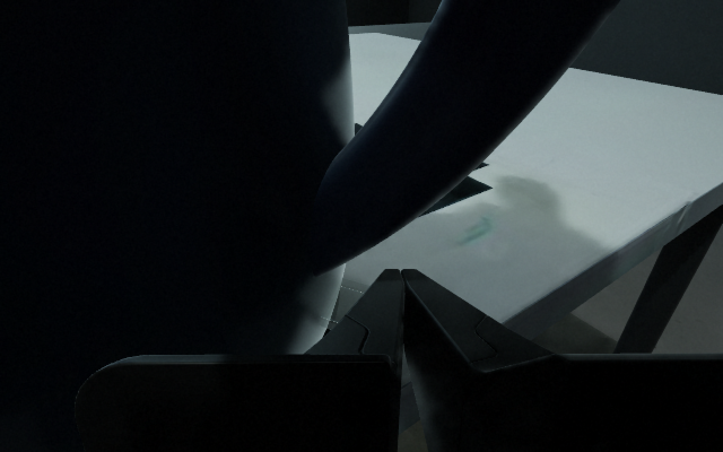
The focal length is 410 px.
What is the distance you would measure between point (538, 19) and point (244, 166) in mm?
48

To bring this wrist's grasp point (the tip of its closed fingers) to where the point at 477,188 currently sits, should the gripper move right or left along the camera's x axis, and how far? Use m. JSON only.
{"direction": "right", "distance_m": 0.063}

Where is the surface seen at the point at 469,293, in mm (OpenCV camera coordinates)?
(45, 28, 173)

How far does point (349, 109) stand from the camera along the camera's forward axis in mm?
99

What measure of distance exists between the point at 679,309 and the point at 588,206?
137.5cm

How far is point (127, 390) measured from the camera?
1.44 inches

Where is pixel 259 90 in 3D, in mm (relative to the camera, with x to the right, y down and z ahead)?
(-16, -21, 65)

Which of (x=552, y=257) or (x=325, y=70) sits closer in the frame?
(x=325, y=70)

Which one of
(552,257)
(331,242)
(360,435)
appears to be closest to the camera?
(360,435)

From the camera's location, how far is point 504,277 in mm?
183

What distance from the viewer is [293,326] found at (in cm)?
9.5

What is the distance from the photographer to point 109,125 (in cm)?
5.2

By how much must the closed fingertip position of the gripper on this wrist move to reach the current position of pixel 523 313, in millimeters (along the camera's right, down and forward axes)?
(55, 18, 54)

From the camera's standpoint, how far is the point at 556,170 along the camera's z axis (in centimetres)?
28.7

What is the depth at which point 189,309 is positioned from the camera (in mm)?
69

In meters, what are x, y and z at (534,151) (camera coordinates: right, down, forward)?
(0.133, -0.057, 0.317)

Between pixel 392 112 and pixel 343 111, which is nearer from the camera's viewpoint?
pixel 392 112

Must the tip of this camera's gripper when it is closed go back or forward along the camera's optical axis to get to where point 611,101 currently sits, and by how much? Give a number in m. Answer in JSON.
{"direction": "forward", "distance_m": 0.343}

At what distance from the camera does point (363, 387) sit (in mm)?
37

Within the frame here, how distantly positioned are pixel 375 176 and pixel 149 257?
0.040 metres

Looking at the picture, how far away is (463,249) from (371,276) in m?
0.051

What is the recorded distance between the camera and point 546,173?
0.925ft

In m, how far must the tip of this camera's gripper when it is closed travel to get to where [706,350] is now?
1.434

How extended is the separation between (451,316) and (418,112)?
3.7cm

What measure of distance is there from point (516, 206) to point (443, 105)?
191 millimetres

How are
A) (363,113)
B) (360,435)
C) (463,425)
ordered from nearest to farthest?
(360,435) → (463,425) → (363,113)
